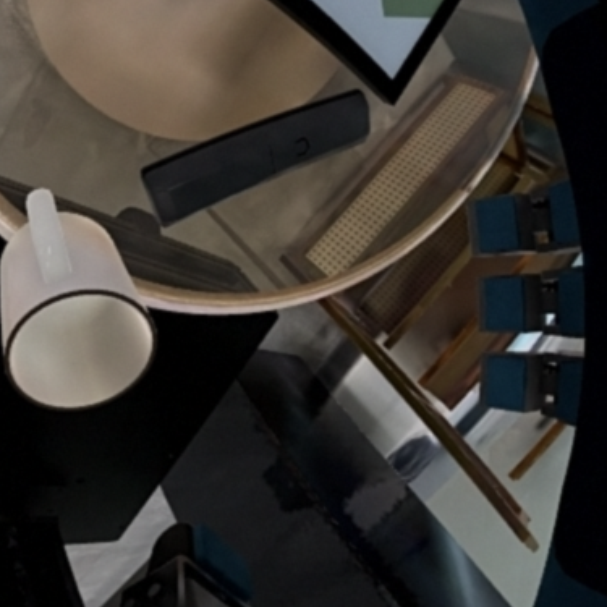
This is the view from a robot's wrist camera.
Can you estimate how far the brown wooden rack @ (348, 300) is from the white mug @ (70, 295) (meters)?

Approximately 0.94 meters.

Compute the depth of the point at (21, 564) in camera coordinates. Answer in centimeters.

Approximately 38 centimeters.

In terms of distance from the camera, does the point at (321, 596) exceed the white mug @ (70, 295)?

yes

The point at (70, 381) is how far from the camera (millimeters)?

215 millimeters.

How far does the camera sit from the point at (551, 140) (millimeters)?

About 965 millimeters from the camera.

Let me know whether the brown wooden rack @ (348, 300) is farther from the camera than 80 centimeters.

yes

